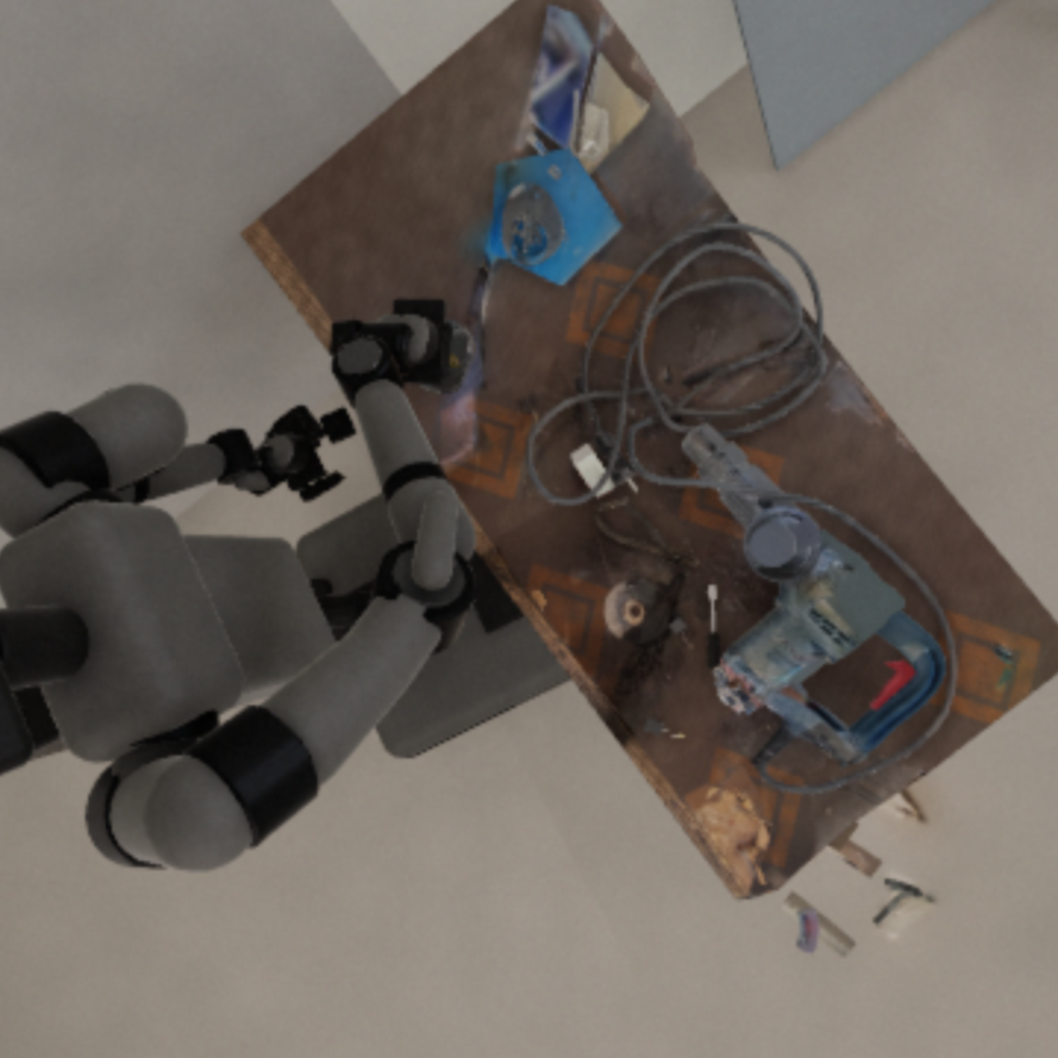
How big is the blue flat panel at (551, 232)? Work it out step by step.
Physical span ≈ 17.8 cm
Edge pixels: (505, 162), (577, 270)
Span in the image = √((577 − 505)² + (270 − 162)²) = 130 px
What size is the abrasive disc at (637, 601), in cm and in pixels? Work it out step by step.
Physical span ≈ 8.2 cm
Edge pixels: (637, 579), (637, 643)
Span in the image = 643 − 579 = 64 px
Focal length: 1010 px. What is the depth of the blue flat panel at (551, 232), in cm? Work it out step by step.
Depth = focal length × physical span ÷ span in the image = 1010 × 17.8 ÷ 130 = 138.3 cm
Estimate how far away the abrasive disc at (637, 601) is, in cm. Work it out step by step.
Depth = focal length × physical span ÷ span in the image = 1010 × 8.2 ÷ 64 = 129.4 cm
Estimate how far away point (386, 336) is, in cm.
109.0
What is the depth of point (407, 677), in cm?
83.8
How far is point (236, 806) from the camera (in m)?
0.707
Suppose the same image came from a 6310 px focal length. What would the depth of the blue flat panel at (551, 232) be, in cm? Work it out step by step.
Depth = focal length × physical span ÷ span in the image = 6310 × 17.8 ÷ 130 = 864.0 cm
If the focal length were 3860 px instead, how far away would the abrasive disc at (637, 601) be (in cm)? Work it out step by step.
Depth = focal length × physical span ÷ span in the image = 3860 × 8.2 ÷ 64 = 494.6 cm
